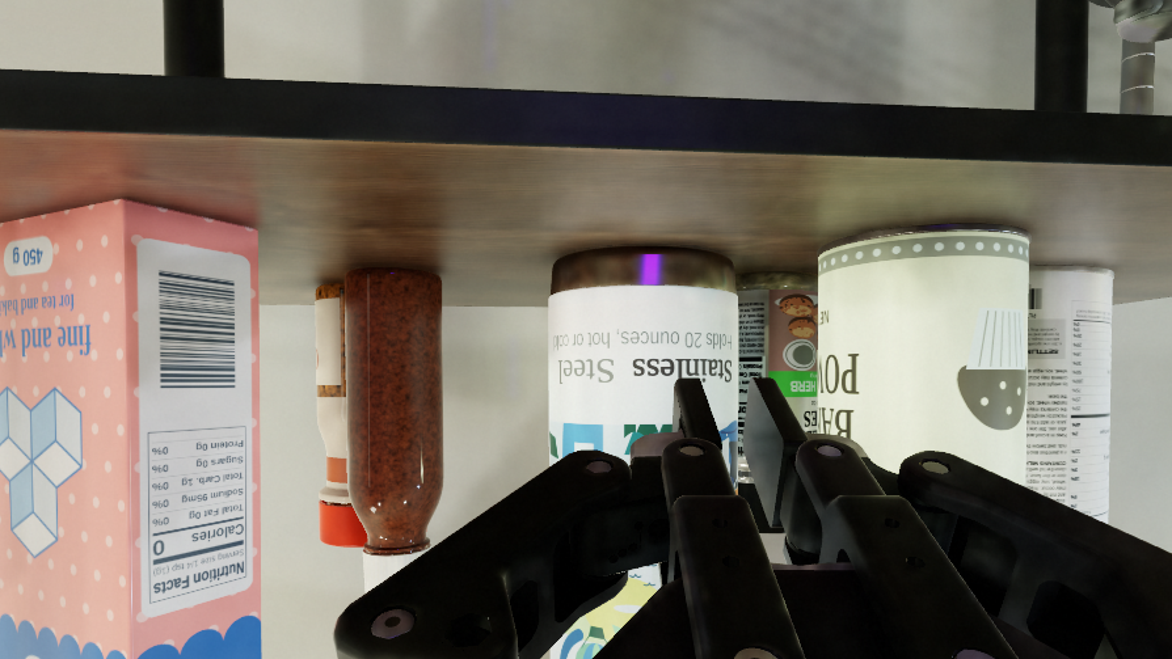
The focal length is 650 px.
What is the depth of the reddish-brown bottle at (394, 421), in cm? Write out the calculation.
Physical size ≈ 12.3 cm
Edges: (393, 267), (396, 554)
Apparent size = √((396 − 393)² + (554 − 267)²) = 287 px
Distance = focal length × physical size / apparent size = 650 × 12.3 / 287 = 27.9 cm
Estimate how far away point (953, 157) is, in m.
0.143
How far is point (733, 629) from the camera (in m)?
0.077
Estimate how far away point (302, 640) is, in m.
0.524
